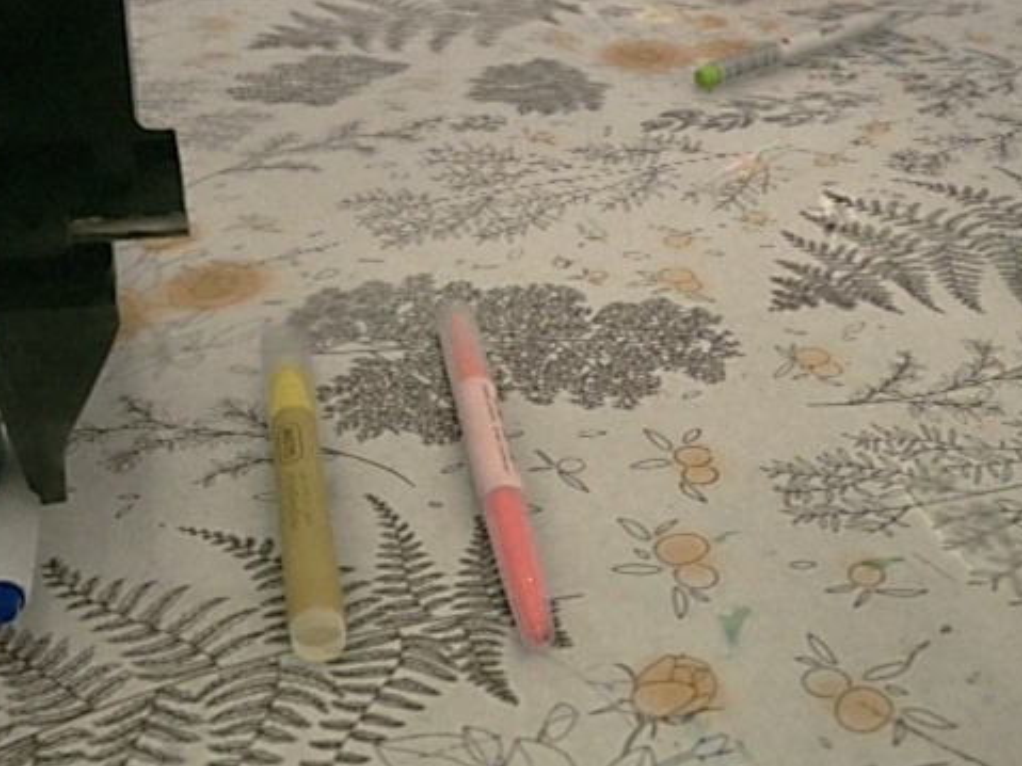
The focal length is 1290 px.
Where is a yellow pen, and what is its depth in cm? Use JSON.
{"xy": [316, 617], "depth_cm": 26.4}
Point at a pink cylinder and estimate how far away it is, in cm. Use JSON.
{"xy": [468, 361], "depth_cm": 34.4}
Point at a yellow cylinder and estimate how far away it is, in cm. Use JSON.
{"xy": [282, 363], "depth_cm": 33.7}
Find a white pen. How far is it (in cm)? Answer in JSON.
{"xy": [807, 45], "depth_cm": 56.7}
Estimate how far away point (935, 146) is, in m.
0.50
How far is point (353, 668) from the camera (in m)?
0.27
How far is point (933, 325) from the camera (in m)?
0.39
